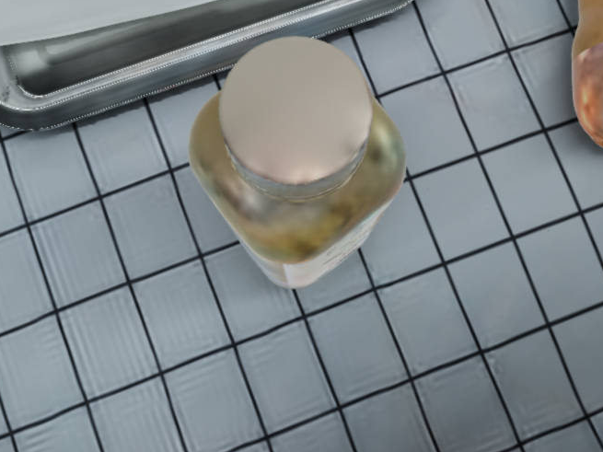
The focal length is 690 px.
Say the depth of the spot at pixel <67, 89>. (in centimetres) No need to be exact.

36 cm

Which is farther away in this picture, the spot at pixel <241, 5> or the spot at pixel <274, 122>?

The spot at pixel <241, 5>

please estimate depth for the spot at pixel <298, 212>
(in centimetres) No need to be exact.

20 cm

What is the depth value of the spot at pixel <169, 4>? (in centimetres) No need to be exact.

36 cm

Estimate the distance from the camera to the spot at pixel <237, 205>. (in centimetres) No need to be exact.

20 cm

camera to the spot at pixel <286, 260> distance pls
(in centimetres) No need to be exact.

22 cm

